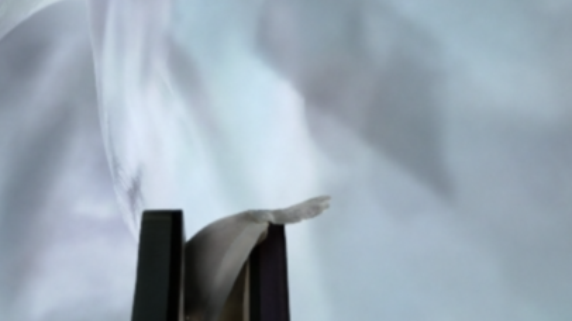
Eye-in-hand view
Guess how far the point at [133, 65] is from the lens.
Around 9.7 inches.

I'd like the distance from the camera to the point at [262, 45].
Around 8.1 inches.

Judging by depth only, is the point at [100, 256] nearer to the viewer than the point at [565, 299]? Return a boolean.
False

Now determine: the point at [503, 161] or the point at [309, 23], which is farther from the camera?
The point at [309, 23].

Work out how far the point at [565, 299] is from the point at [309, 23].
Around 3.6 inches.

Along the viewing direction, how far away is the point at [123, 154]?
Around 10.1 inches.

